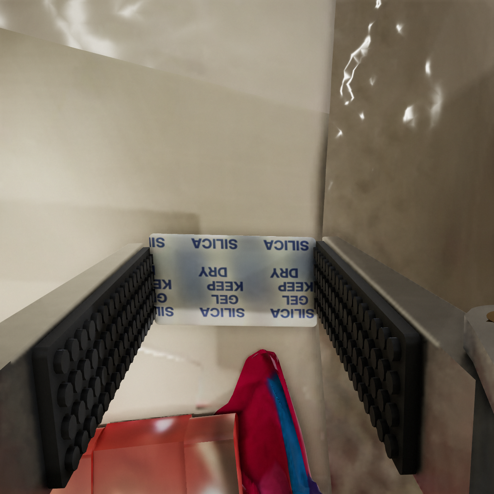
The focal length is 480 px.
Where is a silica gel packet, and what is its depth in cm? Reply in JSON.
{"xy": [268, 274], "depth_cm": 13.0}
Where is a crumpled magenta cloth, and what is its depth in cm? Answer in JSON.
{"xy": [255, 409], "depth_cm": 16.7}
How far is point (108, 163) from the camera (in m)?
0.159
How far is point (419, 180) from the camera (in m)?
0.143
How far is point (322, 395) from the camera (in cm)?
17.3
